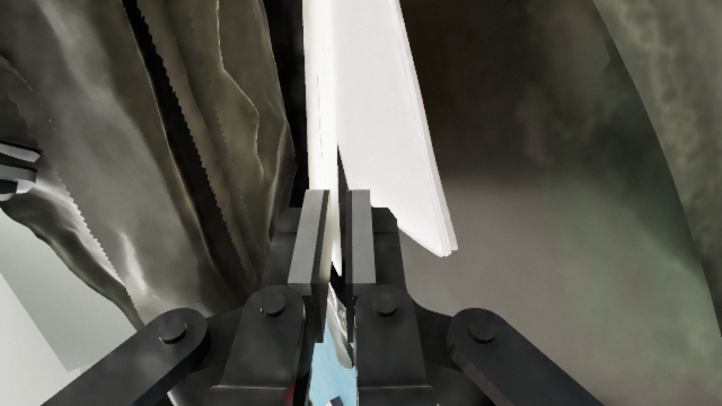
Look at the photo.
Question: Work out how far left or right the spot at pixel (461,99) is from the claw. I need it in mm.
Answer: right 50 millimeters

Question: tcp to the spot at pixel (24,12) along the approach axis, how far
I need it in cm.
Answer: 6.2 centimeters

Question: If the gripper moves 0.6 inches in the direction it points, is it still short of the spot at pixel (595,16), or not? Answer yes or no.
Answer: yes

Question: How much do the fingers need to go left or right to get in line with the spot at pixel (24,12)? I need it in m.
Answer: left 0.108 meters

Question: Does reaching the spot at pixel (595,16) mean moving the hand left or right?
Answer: right

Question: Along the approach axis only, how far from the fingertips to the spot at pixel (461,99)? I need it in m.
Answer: 0.080 meters

